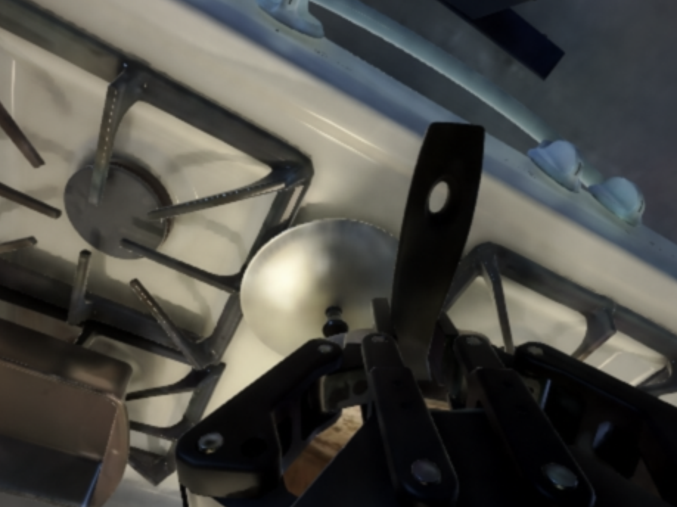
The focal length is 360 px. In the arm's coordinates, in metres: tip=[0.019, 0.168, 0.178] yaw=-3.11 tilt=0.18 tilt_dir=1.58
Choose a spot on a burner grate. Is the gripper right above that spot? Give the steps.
Burner grate: at (552, 285)
Going straight down, the gripper lands at: (379, 213)
Error right in the image: about 0.146 m
Error up in the image: about -0.057 m
Image right, in the arm's axes = (cos(yaw), sin(yaw)) = (cos(-3.11), sin(-3.11)) = (-1.000, -0.032)
Image up, in the arm's axes = (-sin(yaw), cos(yaw)) = (0.032, -1.000)
Move = error right * image right + error up * image up = 0.146 * (-1.000, -0.032) + (-0.057) * (0.032, -1.000) = (-0.148, 0.052) m
New position = tip + move = (0.019, 0.168) + (-0.148, 0.052) = (-0.129, 0.220) m
Length of the move = sqrt((-0.148)^2 + 0.052^2) = 0.157 m
Lined up (within 0.02 m)? 0.157 >= 0.02, so no
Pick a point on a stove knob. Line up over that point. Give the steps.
Stove knob: at (297, 8)
Going straight down, the gripper lands at: (379, 213)
Error right in the image: about -0.064 m
Error up in the image: about 0.135 m
Image right, in the arm's axes = (cos(yaw), sin(yaw)) = (cos(-3.11), sin(-3.11)) = (-1.000, -0.032)
Image up, in the arm's axes = (-sin(yaw), cos(yaw)) = (0.032, -1.000)
Move = error right * image right + error up * image up = -0.064 * (-1.000, -0.032) + 0.135 * (0.032, -1.000) = (0.068, -0.133) m
New position = tip + move = (0.019, 0.168) + (0.068, -0.133) = (0.087, 0.035) m
Length of the move = sqrt(0.068^2 + (-0.133)^2) = 0.149 m
Lined up already (within 0.02 m)? 0.149 >= 0.02, so no
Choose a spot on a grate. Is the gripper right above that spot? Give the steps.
Grate: at (165, 467)
Going straight down, the gripper lands at: (379, 213)
Error right in the image: about -0.247 m
Error up in the image: about -0.347 m
Image right, in the arm's axes = (cos(yaw), sin(yaw)) = (cos(-3.11), sin(-3.11)) = (-1.000, -0.032)
Image up, in the arm's axes = (-sin(yaw), cos(yaw)) = (0.032, -1.000)
Move = error right * image right + error up * image up = -0.247 * (-1.000, -0.032) + (-0.347) * (0.032, -1.000) = (0.236, 0.355) m
New position = tip + move = (0.019, 0.168) + (0.236, 0.355) = (0.255, 0.523) m
Length of the move = sqrt(0.236^2 + 0.355^2) = 0.426 m
Lined up (within 0.02 m)? 0.426 >= 0.02, so no
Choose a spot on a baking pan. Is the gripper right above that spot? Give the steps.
Baking pan: at (68, 410)
Going straight down, the gripper lands at: (379, 213)
Error right in the image: about -0.308 m
Error up in the image: about -0.212 m
Image right, in the arm's axes = (cos(yaw), sin(yaw)) = (cos(-3.11), sin(-3.11)) = (-1.000, -0.032)
Image up, in the arm's axes = (-sin(yaw), cos(yaw)) = (0.032, -1.000)
Move = error right * image right + error up * image up = -0.308 * (-1.000, -0.032) + (-0.212) * (0.032, -1.000) = (0.301, 0.222) m
New position = tip + move = (0.019, 0.168) + (0.301, 0.222) = (0.320, 0.390) m
Length of the move = sqrt(0.301^2 + 0.222^2) = 0.374 m
Lined up (within 0.02 m)? 0.374 >= 0.02, so no
